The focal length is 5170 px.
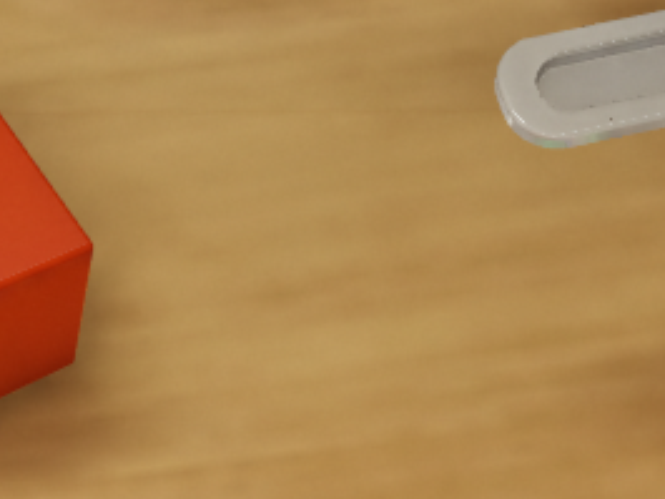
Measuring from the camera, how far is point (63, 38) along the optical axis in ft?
2.73

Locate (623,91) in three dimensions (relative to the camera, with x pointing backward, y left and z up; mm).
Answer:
(-772, -43, 24)

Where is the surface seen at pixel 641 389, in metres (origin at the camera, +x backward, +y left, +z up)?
(-0.807, -0.048, -0.022)

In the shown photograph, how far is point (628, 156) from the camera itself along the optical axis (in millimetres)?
832

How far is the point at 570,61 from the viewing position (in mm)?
773

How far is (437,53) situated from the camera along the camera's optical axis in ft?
2.75

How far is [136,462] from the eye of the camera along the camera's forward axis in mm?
788

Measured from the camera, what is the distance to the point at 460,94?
2.740ft

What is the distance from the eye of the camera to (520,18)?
84.5 cm

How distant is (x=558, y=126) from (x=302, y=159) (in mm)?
70

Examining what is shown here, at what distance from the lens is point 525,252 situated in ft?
2.69

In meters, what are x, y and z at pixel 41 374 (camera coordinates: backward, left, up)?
(-0.793, 0.044, -0.019)

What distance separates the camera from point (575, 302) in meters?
0.81
